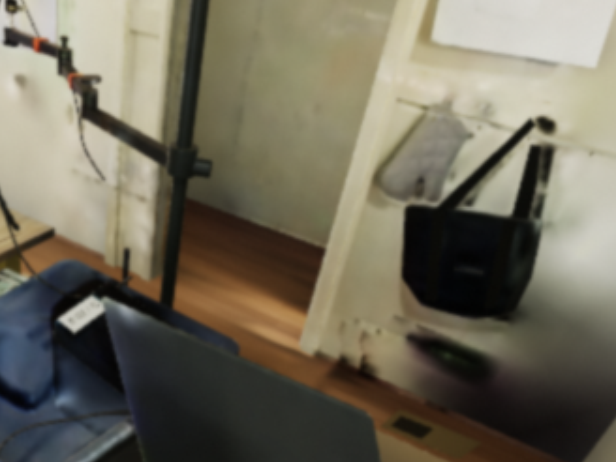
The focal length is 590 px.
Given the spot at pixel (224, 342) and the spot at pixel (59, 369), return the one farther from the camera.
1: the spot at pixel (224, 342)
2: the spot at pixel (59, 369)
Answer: 1
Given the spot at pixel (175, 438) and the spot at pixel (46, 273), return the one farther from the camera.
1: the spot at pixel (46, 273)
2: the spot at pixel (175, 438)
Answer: 1
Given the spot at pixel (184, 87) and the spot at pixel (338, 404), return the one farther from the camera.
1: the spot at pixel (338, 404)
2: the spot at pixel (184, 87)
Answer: 2
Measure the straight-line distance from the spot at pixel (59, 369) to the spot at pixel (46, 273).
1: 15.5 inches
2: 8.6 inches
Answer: 2
